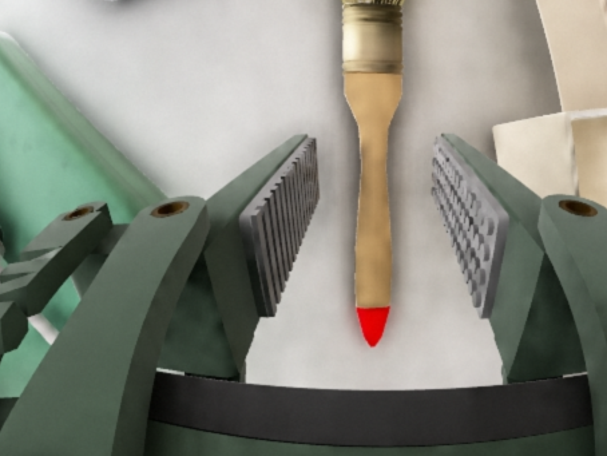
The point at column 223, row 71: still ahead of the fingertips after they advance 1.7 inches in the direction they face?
no

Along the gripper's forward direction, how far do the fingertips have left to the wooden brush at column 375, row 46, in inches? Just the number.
1

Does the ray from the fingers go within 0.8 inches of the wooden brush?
no

